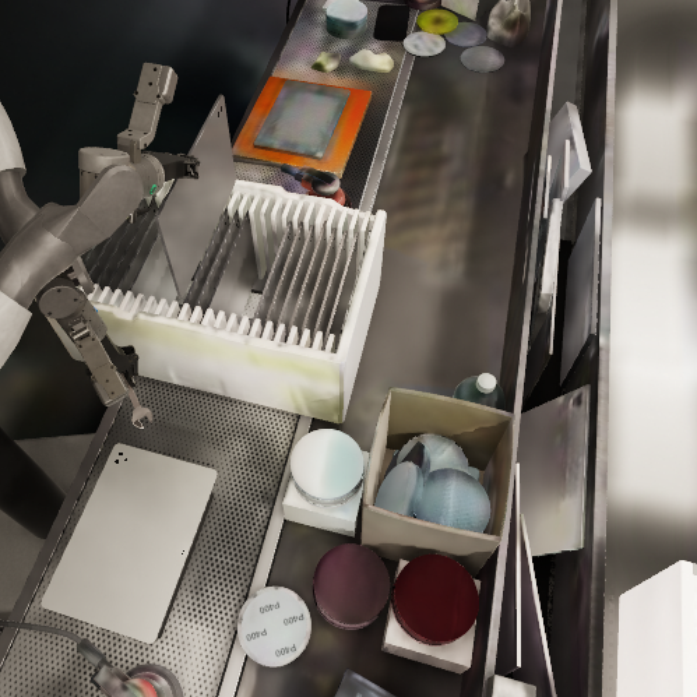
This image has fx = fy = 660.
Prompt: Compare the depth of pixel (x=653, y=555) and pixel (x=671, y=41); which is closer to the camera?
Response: Pixel (x=653, y=555).

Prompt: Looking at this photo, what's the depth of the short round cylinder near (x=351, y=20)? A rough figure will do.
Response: About 1.9 m.

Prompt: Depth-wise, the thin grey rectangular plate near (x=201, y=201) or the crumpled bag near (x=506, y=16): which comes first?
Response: The thin grey rectangular plate.

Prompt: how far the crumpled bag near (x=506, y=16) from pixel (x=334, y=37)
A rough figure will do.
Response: About 0.5 m.

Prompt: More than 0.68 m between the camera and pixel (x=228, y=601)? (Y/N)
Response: Y.

